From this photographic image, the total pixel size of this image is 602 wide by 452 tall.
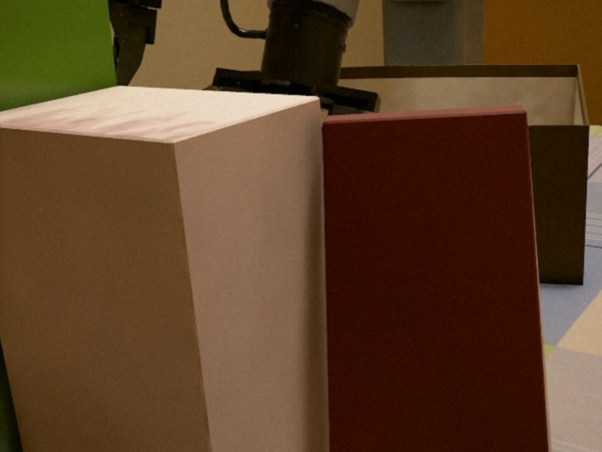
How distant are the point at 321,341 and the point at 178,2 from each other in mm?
1727

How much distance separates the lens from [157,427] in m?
0.37

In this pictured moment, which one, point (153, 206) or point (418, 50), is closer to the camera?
point (153, 206)

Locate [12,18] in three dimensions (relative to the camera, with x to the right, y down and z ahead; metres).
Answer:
(-0.137, -0.099, 0.409)

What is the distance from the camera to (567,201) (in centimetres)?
60.3

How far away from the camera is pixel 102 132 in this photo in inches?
13.39

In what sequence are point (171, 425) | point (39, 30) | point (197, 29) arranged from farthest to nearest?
1. point (197, 29)
2. point (39, 30)
3. point (171, 425)

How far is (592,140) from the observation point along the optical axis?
3.238 ft

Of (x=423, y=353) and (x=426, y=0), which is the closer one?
(x=423, y=353)

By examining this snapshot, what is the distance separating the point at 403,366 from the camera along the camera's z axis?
1.309ft

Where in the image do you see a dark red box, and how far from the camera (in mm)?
(467, 311), 388 mm

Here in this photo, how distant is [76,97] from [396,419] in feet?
0.74

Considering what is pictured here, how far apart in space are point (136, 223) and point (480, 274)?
0.15 metres

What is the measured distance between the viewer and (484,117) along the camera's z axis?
1.240ft

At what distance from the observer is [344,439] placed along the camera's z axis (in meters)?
0.41

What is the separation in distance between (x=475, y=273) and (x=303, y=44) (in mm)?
359

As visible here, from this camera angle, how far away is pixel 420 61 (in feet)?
3.91

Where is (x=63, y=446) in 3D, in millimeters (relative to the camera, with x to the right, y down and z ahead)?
(-116, 107, 419)
